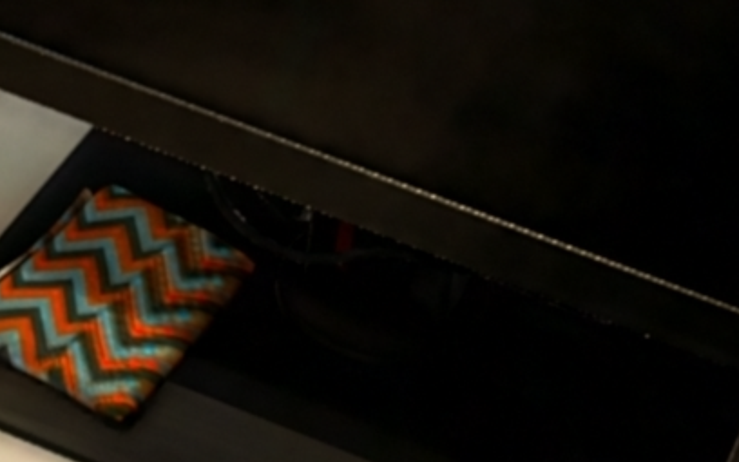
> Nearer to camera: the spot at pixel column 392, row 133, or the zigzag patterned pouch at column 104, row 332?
the spot at pixel column 392, row 133
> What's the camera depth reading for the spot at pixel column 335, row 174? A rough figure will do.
32 inches
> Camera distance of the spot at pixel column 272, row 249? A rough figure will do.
36 inches
